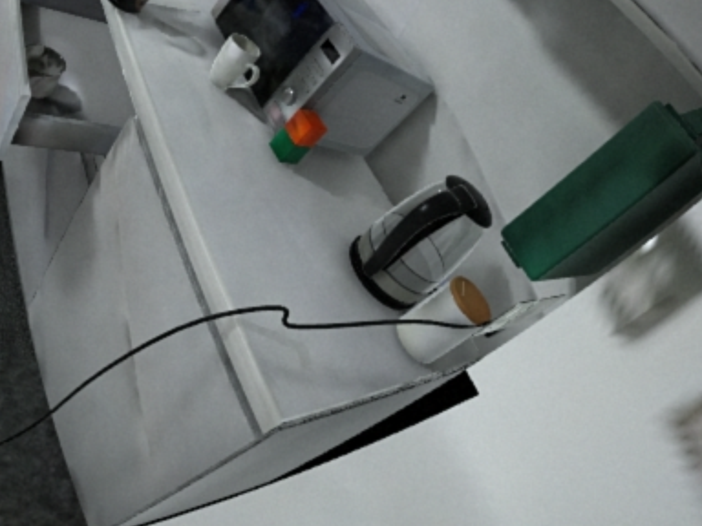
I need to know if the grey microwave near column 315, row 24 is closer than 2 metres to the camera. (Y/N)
Y
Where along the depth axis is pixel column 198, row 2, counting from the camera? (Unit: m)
That's 1.219 metres.
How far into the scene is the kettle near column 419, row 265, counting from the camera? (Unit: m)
The kettle near column 419, row 265 sits about 0.907 metres away.
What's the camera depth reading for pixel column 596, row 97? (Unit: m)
Looks like 0.941 metres.
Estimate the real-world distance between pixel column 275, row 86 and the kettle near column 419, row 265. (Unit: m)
Around 0.461 metres, point to point.
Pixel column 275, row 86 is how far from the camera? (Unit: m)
1.036 metres or so.
